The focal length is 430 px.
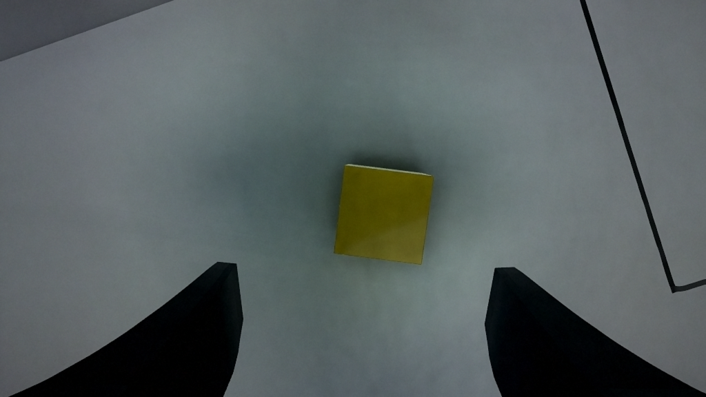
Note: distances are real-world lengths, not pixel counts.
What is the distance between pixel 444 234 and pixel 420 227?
45mm

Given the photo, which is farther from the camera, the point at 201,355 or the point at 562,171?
the point at 562,171

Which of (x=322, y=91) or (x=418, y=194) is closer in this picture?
(x=418, y=194)

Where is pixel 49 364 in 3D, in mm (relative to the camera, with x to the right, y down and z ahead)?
(-174, 96, 247)

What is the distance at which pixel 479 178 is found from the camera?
0.750ft

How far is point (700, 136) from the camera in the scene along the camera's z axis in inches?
8.76

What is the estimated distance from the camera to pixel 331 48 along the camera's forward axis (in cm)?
22.5

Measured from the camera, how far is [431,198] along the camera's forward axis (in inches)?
9.08

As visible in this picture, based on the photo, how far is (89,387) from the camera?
0.228ft

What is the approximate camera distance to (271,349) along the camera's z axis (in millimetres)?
242

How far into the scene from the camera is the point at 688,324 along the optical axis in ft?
0.761

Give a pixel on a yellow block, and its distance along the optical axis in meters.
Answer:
(391, 231), 0.192 meters

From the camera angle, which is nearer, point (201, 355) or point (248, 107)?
point (201, 355)

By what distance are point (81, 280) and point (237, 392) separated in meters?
0.108

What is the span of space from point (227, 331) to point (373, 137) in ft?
0.473

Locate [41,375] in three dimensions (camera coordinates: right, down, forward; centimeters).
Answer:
(-17.9, 10.2, 24.8)

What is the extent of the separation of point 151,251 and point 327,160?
11.1 centimetres

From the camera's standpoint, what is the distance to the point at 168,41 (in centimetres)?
22.8
